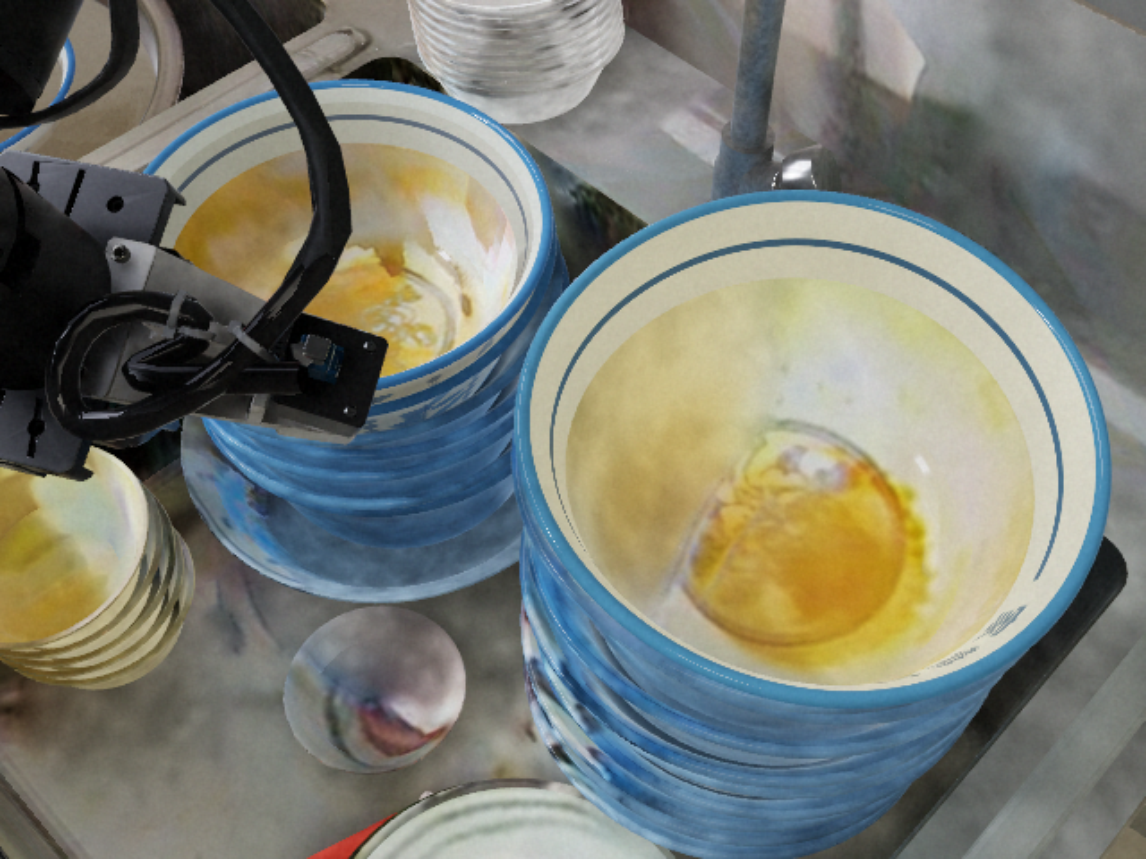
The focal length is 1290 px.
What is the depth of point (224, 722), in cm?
71.5
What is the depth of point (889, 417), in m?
0.519
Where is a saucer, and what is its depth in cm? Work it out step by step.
Position in the image: (393, 675)
Edge pixels: (310, 754), (438, 626)
Size in pixels = √((438 − 310)² + (754 − 626)²) = 181 px
Real size ≈ 9.9 cm
Depth = focal length × real size / size in pixels = 1290 × 9.9 / 181 = 70.6 cm
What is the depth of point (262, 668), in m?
0.734
